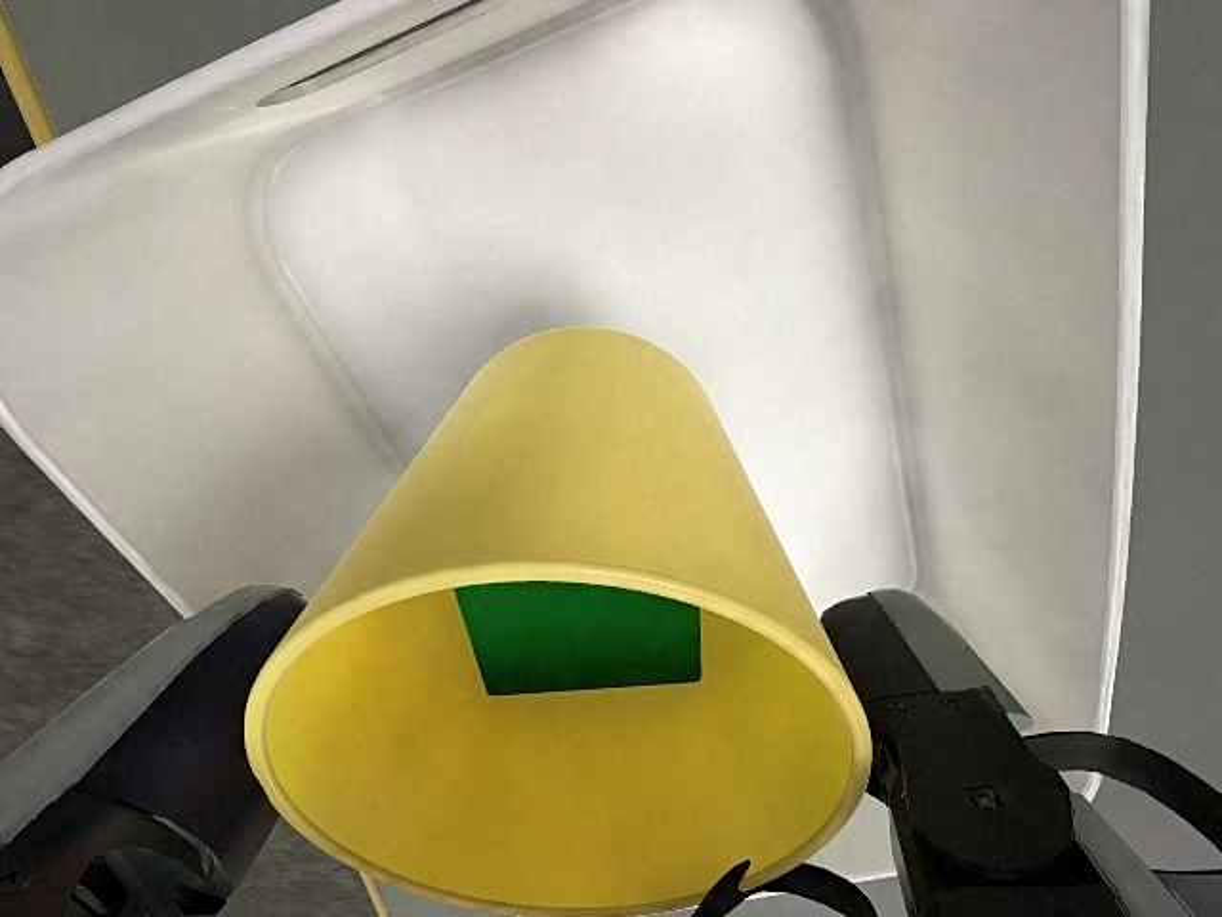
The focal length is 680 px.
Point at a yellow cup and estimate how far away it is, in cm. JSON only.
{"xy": [653, 805], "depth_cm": 11.7}
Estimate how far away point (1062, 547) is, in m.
0.17
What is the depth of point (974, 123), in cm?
13.8
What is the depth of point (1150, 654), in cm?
30.9
